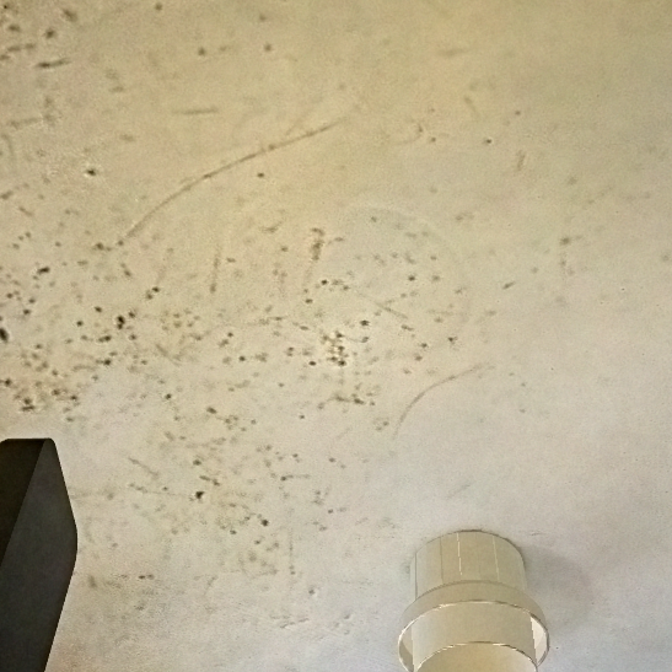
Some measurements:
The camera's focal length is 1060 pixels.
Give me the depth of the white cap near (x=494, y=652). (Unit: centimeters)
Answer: 53.2
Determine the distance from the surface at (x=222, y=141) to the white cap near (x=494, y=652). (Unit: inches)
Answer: 11.7
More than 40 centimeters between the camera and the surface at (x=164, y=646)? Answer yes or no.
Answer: yes
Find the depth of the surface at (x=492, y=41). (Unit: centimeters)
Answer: 36.4
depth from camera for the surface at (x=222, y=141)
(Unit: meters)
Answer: 0.392
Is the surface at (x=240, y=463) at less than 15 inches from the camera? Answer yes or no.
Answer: no
